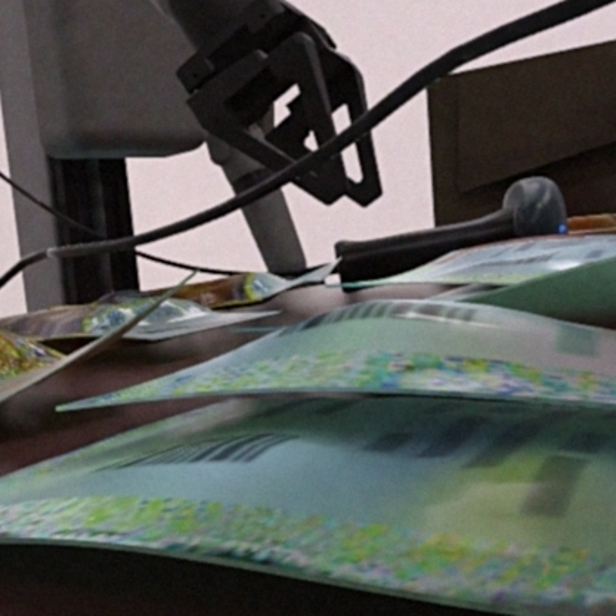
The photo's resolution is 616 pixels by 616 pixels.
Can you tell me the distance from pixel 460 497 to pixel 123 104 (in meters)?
0.840

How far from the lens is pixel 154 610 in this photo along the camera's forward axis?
0.088m

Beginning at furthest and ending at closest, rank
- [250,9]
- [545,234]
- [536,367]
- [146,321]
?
[545,234], [250,9], [146,321], [536,367]

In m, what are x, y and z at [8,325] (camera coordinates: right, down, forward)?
(-0.132, 0.008, 0.382)

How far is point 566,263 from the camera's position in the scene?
22.6 cm

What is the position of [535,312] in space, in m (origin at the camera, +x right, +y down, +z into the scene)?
(0.048, 0.001, 0.187)

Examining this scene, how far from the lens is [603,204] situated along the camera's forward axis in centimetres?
87.9

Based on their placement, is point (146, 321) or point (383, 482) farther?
point (146, 321)

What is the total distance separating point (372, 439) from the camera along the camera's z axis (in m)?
0.120

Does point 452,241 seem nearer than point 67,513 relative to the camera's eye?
No

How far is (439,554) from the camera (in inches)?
3.14

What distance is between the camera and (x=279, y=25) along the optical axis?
1.532 ft

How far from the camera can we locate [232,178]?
1.165m

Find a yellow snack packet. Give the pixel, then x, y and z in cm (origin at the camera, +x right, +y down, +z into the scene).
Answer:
(228, 294), at (-4.6, -0.8, 50.8)

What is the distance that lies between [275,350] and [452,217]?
0.851 meters

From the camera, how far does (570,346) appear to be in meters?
0.119

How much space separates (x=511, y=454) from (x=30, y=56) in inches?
34.78

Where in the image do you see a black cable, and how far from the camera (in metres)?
[371, 117], 0.238 metres

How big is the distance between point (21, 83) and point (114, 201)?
162 mm
